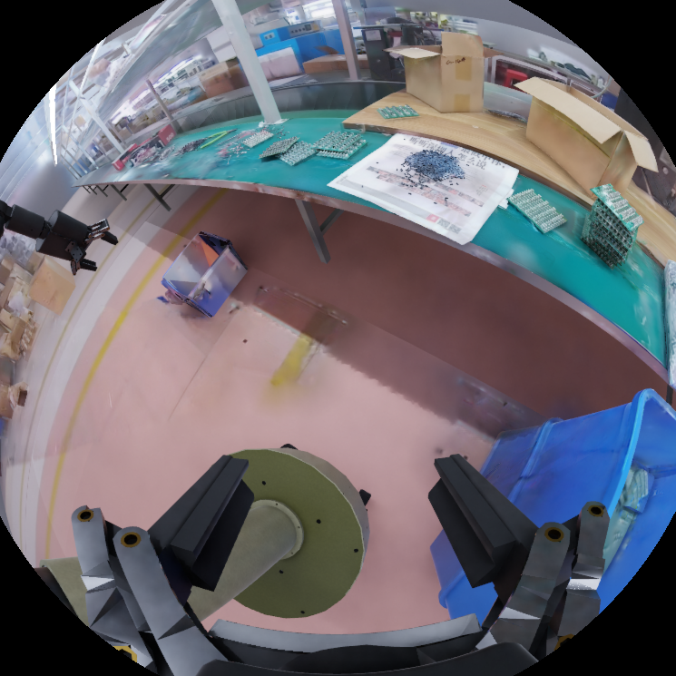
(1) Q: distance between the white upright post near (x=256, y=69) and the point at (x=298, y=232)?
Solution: 40.5 in
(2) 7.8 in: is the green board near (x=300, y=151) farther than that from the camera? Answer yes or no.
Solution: Yes
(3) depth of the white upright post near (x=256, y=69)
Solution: 17.4 in
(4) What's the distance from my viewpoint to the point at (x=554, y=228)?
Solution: 11.8 in
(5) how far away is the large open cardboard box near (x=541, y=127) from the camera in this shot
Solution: 12.1 in
